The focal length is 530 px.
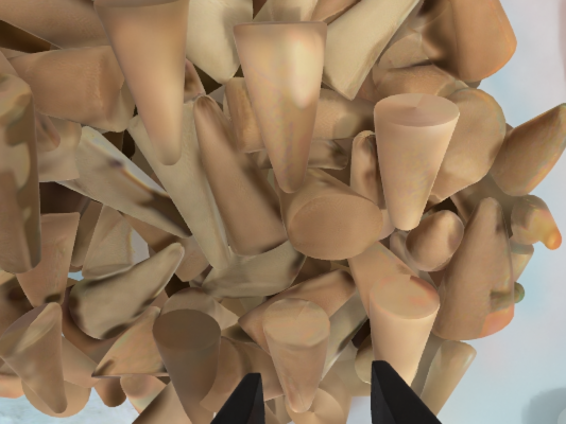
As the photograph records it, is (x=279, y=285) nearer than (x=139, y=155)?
Yes

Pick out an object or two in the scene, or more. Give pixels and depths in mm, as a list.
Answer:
- tan cone (415, 136): 107 mm
- brown cone (195, 355): 132 mm

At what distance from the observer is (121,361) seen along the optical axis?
0.488 feet

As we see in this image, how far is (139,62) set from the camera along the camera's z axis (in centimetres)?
10.7

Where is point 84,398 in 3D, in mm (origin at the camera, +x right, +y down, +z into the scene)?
(-61, 57, 164)

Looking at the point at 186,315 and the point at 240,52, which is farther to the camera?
the point at 186,315

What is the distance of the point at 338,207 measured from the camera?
12.9 centimetres

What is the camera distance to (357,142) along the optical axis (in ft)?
0.393

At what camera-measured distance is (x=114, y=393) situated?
0.533 ft

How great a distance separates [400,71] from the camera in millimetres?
135

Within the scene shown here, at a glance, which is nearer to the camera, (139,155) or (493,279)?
(493,279)

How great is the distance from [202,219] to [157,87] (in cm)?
3.4

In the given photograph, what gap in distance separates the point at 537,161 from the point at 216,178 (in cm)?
7.7

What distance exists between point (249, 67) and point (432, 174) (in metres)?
0.045

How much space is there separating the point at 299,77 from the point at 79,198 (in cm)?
7.0

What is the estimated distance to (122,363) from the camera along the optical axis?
14.8 centimetres

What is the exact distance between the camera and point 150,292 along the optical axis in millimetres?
145

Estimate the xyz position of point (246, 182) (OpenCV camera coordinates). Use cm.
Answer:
(-0.9, -0.7, 12.9)
